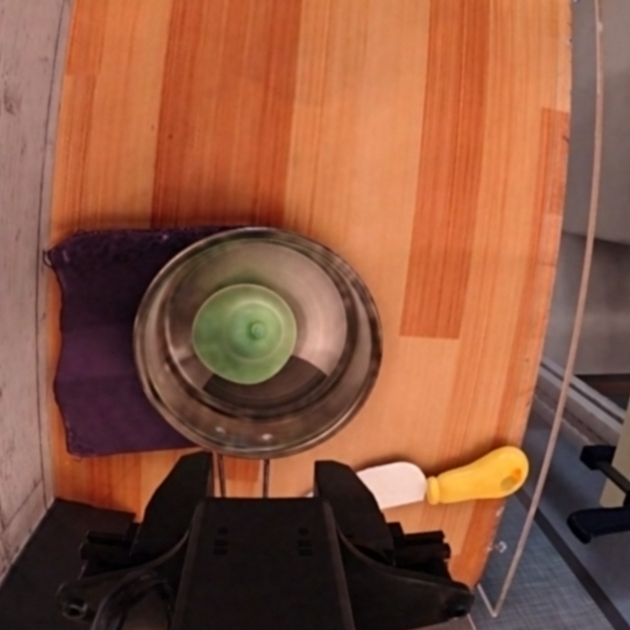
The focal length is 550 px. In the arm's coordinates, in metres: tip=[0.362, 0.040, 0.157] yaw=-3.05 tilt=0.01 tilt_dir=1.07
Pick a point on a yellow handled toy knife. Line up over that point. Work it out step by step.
Yellow handled toy knife: at (389, 485)
Spot straight below the gripper: (264, 405)
Gap right in the picture: about 0.064 m
Gap up in the picture: about -0.049 m
Picture right, in the arm's axes = (cos(yaw), sin(yaw)) = (cos(-3.05), sin(-3.05)) = (-0.996, -0.091)
Picture up, in the arm's axes = (-sin(yaw), cos(yaw)) = (0.091, -0.996)
Move = gap right * picture right + gap up * picture up = 0.064 * (-0.996, -0.091) + (-0.049) * (0.091, -0.996) = (-0.068, 0.043) m
Target = tip + move = (0.362, 0.040) + (-0.068, 0.043) = (0.294, 0.083) m
Length of the move = sqrt((-0.068)^2 + 0.043^2) = 0.080 m
Lined up to begin with (within 0.02 m)? 0.080 >= 0.02, so no
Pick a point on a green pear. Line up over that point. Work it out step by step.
Green pear: at (246, 327)
Spot straight below the gripper: (264, 405)
Gap right in the picture: about -0.006 m
Gap up in the picture: about 0.052 m
Picture right, in the arm's axes = (cos(yaw), sin(yaw)) = (cos(-3.05), sin(-3.05)) = (-0.996, -0.091)
Picture up, in the arm's axes = (-sin(yaw), cos(yaw)) = (0.091, -0.996)
Move = gap right * picture right + gap up * picture up = -0.006 * (-0.996, -0.091) + 0.052 * (0.091, -0.996) = (0.011, -0.051) m
Target = tip + move = (0.362, 0.040) + (0.011, -0.051) = (0.373, -0.011) m
Length of the move = sqrt(0.011^2 + (-0.051)^2) = 0.052 m
Lined up to begin with (within 0.02 m)? 0.052 >= 0.02, so no
